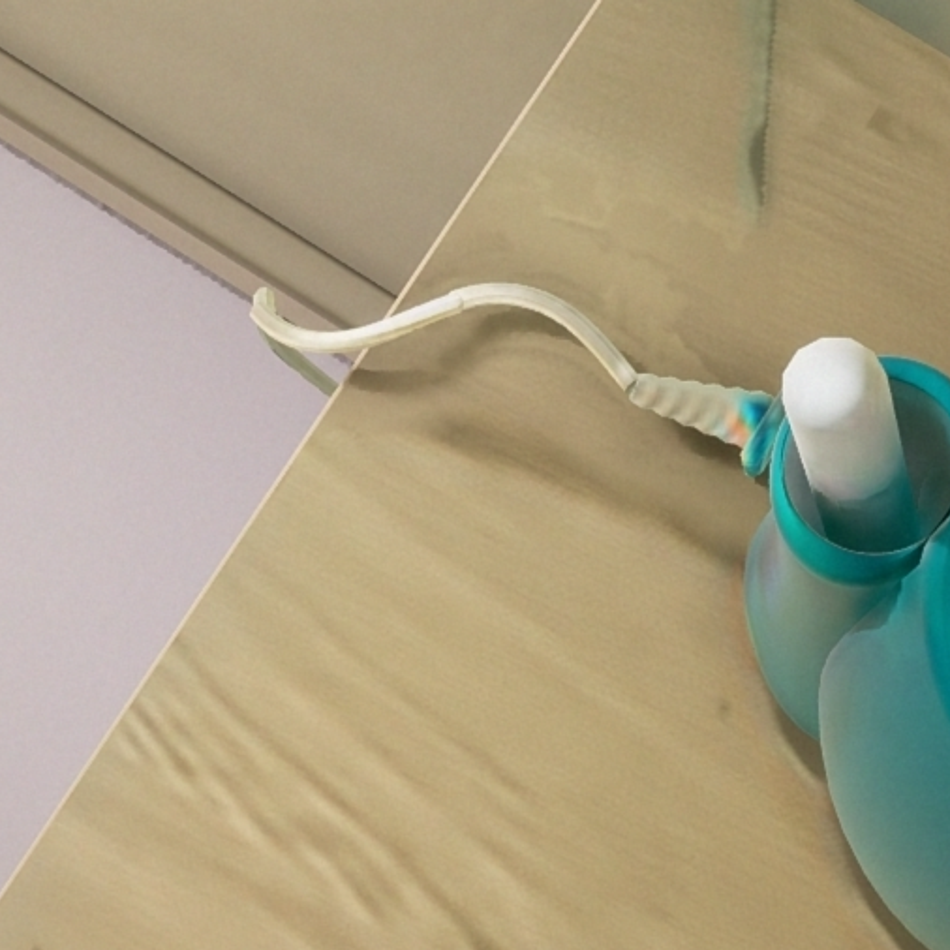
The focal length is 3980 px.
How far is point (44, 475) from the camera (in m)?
1.38
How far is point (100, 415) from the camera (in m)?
1.38
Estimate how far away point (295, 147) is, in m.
1.10
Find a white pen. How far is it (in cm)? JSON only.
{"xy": [843, 434], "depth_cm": 47.0}
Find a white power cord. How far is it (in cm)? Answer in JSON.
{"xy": [731, 419], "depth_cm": 60.6}
